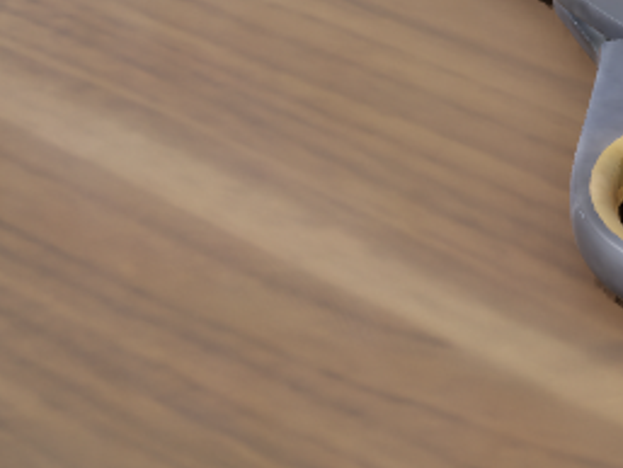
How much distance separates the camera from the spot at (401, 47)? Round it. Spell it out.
twenty-two inches
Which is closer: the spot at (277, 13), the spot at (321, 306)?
the spot at (321, 306)
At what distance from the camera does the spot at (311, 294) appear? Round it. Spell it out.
twenty inches
